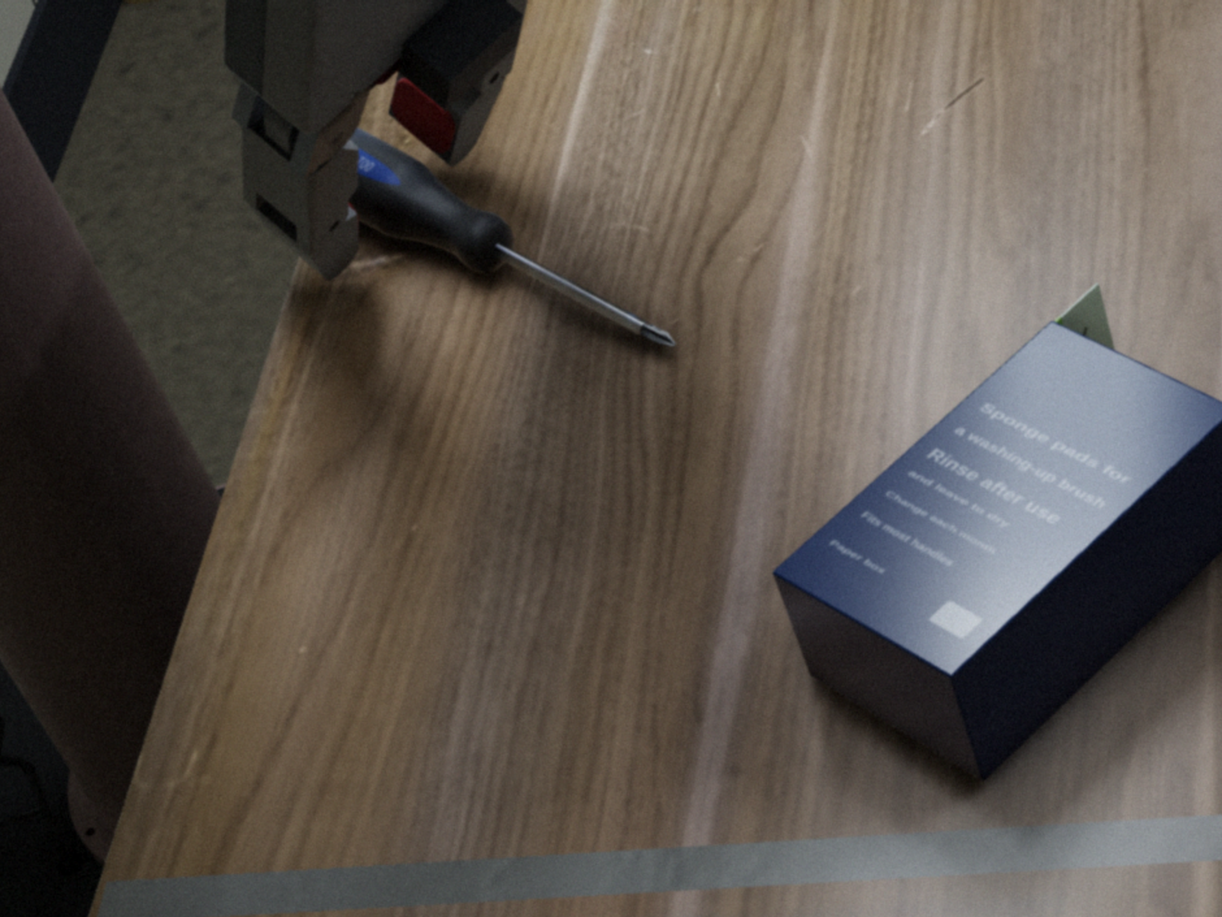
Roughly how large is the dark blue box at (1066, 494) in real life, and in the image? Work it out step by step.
Actual size ≈ 15.5 cm
Opposite edges: (853, 701), (1182, 383)
Size in pixels = sqrt((1182 - 853)^2 + (701 - 383)^2) = 458 px
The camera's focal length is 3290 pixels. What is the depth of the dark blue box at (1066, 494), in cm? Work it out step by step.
Distance from the camera = focal length * actual size / size in pixels = 3290 * 15.5 / 458 = 111.3 cm
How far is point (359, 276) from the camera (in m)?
1.350
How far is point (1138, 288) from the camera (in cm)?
123.4
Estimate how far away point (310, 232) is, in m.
1.271
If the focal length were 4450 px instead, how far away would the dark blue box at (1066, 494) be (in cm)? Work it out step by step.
Distance from the camera = focal length * actual size / size in pixels = 4450 * 15.5 / 458 = 150.6 cm
